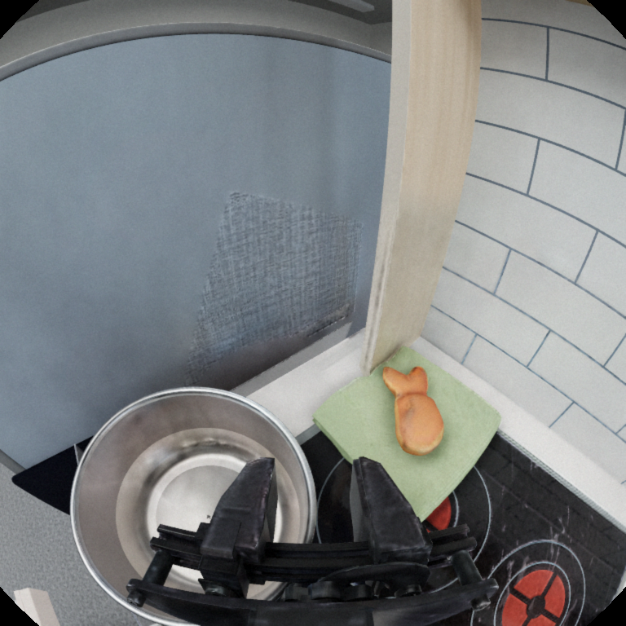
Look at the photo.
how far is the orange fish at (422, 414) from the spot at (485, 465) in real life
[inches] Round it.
3 inches

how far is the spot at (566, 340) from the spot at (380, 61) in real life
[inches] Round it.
12 inches

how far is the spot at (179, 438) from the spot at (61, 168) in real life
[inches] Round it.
7 inches

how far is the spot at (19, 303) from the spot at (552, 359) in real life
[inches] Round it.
14 inches

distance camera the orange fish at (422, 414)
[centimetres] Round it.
15 centimetres

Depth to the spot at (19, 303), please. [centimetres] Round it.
12 centimetres

